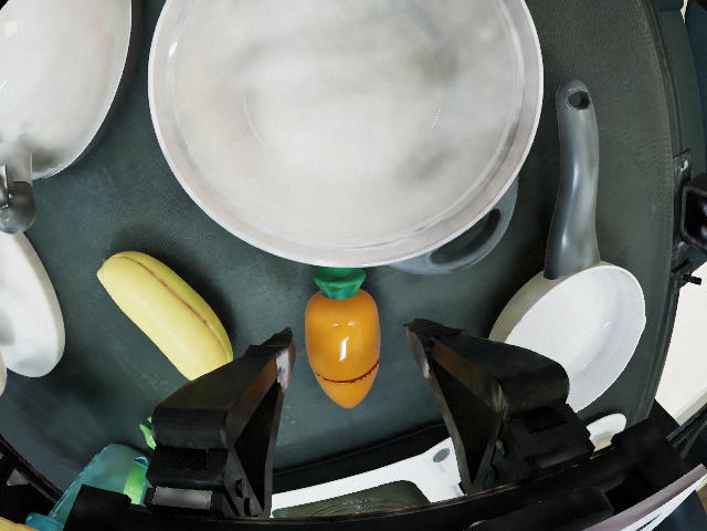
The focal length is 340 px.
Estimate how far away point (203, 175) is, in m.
0.096
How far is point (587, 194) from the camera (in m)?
0.126
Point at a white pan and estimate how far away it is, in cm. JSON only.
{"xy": [603, 305], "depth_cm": 18.8}
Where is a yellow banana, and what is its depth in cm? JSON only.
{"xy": [154, 298], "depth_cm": 13.3}
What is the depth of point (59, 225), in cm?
14.3
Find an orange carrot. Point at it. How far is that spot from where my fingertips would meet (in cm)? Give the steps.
Where the fingertips would meet: pixel (349, 330), depth ≈ 15.3 cm
Orange carrot: pixel (347, 337), depth ≈ 14.0 cm
Ahead = object depth - fingertip depth = 14.0 - 15.3 = -1.3 cm
Right of the fingertips ≈ -0.1 cm
Down from the fingertips ≈ 0.0 cm
Distance = sqrt(ahead^2 + right^2 + down^2) = sqrt((-1.3)^2 + (-0.1)^2 + 0.0^2) = 1.3 cm
